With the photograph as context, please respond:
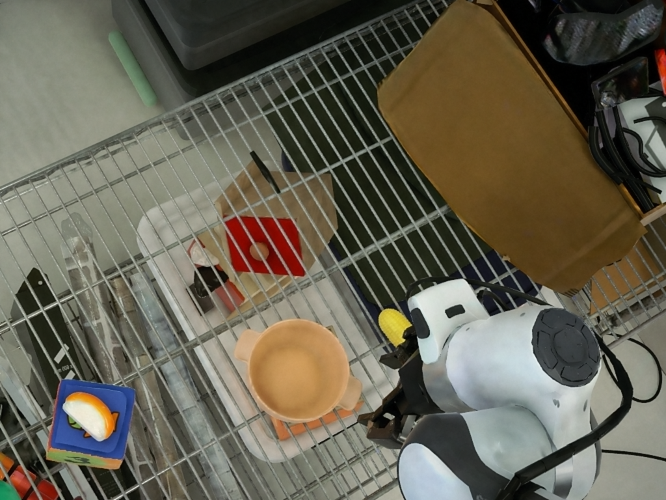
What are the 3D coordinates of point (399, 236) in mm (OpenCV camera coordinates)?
(86, -18, 1479)

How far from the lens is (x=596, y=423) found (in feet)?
3.357

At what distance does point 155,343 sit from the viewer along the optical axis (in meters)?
1.882

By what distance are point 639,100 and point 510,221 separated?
0.224 m

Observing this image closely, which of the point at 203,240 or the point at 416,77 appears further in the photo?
the point at 203,240

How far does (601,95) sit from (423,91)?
249mm

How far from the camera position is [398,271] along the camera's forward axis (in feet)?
5.953

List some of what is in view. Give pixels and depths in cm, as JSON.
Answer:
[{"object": "cardboard box", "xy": [512, 186], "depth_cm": 141.0}, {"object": "peach bowl", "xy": [300, 386], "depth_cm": 135.4}]

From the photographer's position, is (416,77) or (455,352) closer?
(455,352)

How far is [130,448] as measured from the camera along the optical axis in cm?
181.0

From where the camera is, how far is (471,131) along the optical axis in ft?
4.659

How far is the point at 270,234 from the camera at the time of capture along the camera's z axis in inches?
62.56

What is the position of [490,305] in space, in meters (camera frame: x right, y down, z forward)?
(0.256, 0.089, 1.852)

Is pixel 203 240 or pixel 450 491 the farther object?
pixel 203 240

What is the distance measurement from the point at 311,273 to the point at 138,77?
602 mm

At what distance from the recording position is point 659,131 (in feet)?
4.300

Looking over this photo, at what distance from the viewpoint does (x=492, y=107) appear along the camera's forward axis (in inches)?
54.55

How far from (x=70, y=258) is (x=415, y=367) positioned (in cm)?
91.8
